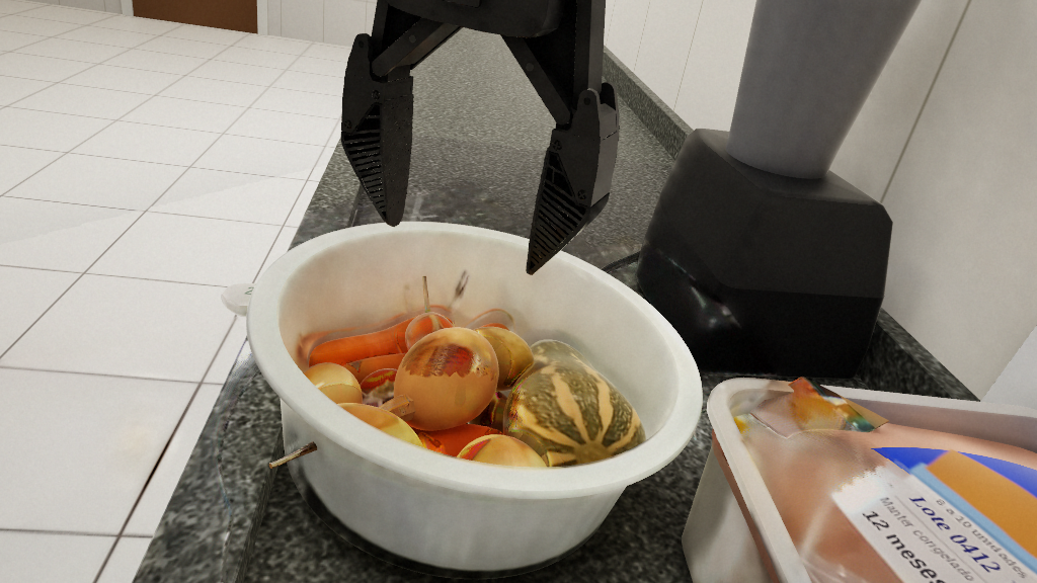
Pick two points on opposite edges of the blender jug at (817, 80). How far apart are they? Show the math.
Real size ~ 10.0 cm
Endpoints: (743, 65), (871, 92)
Size in pixels = sqrt((871 - 743)**2 + (92 - 65)**2) = 131 px
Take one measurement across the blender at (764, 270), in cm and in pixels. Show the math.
Real size ~ 21.5 cm
Endpoints: (648, 227), (878, 313)
Size in pixels = sqrt((878 - 648)**2 + (313 - 227)**2) = 246 px
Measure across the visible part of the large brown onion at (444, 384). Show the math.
Real size ~ 6.7 cm
Endpoints: (421, 430), (472, 330)
Size in pixels = sqrt((472 - 421)**2 + (430 - 330)**2) = 112 px
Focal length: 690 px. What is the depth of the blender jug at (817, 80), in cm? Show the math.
Distance from the camera = focal length * real size / size in pixels = 690 * 10.0 / 131 = 52.7 cm
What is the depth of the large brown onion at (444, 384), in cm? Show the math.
Distance from the camera = focal length * real size / size in pixels = 690 * 6.7 / 112 = 41.3 cm
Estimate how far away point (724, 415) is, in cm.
34.4
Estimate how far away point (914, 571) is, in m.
0.253
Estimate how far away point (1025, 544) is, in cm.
25.3
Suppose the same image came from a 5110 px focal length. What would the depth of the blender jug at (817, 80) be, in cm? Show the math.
Distance from the camera = focal length * real size / size in pixels = 5110 * 10.0 / 131 = 390.1 cm
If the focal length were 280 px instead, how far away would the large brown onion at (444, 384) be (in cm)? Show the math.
Distance from the camera = focal length * real size / size in pixels = 280 * 6.7 / 112 = 16.8 cm
